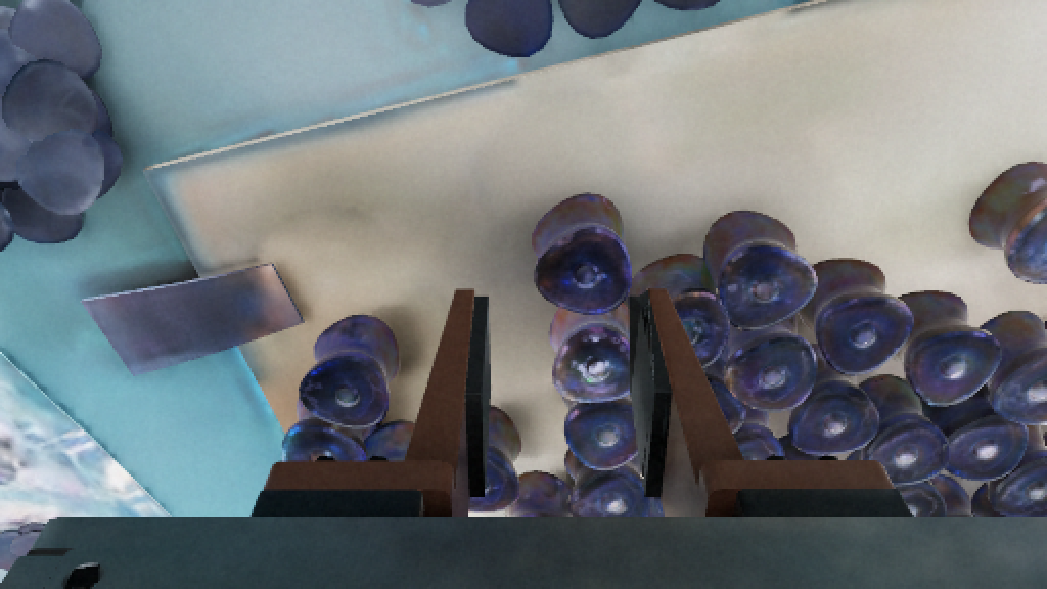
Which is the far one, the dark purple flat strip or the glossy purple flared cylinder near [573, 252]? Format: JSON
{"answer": "dark purple flat strip"}
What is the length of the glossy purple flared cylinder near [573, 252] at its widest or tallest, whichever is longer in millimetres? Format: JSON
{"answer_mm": 30}
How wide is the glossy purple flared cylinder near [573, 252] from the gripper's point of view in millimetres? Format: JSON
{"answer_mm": 21}
